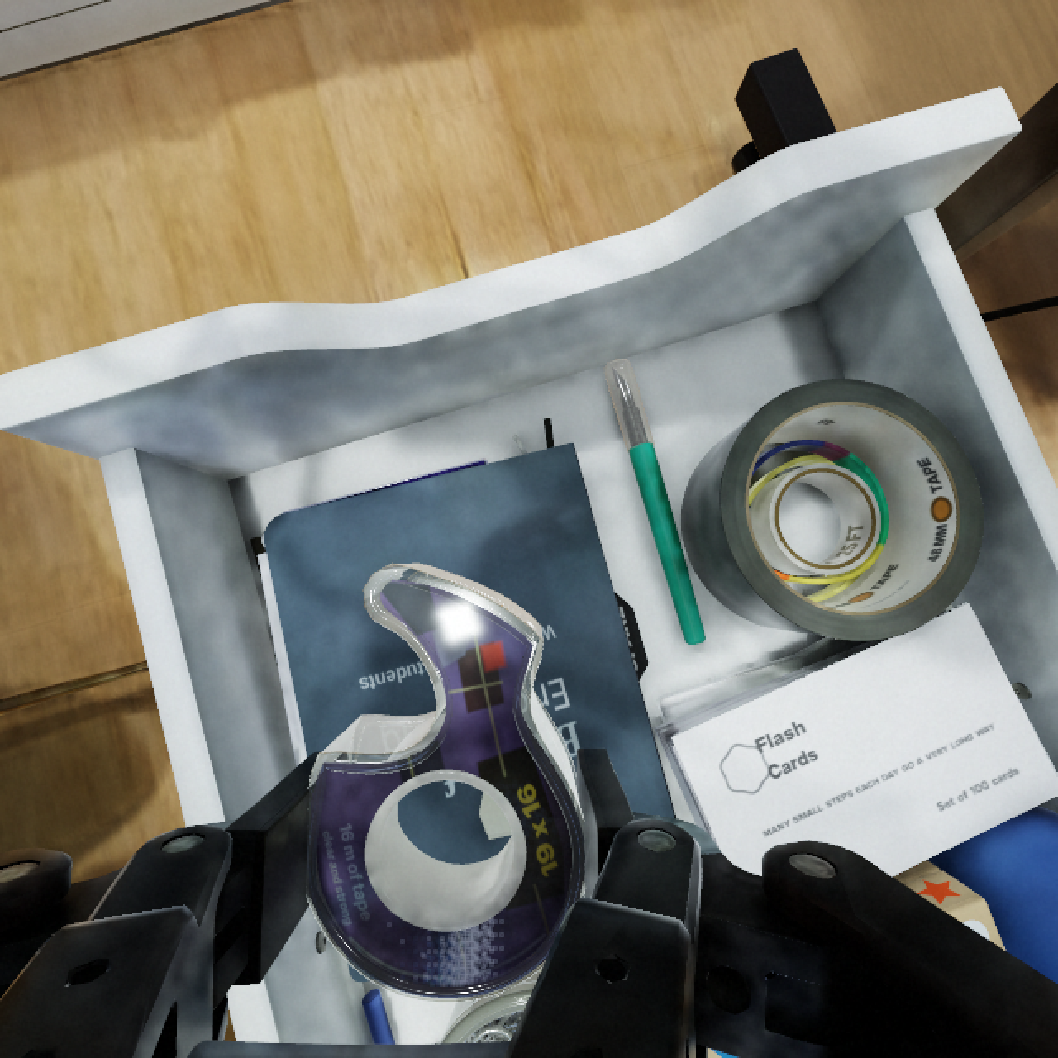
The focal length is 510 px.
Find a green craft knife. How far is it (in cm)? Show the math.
Location: (647, 485)
Endpoints: (640, 444), (697, 644)
Apparent size = √((697 - 640)² + (644 - 444)²) = 208 px
Real size ≈ 9.1 cm
Distance = focal length · real size / apparent size = 510 · 9.1 / 208 = 22.3 cm
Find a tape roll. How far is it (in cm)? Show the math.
Location: (467, 624)
Endpoints: (445, 571), (445, 1001)
Apparent size = 1001 - 571 = 430 px
Real size ≈ 7.7 cm
Distance = focal length · real size / apparent size = 510 · 7.7 / 430 = 9.1 cm
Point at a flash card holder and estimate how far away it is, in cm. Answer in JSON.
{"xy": [743, 678], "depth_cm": 22.3}
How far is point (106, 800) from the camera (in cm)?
69.1
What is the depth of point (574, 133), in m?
0.805
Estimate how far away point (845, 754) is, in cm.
19.3
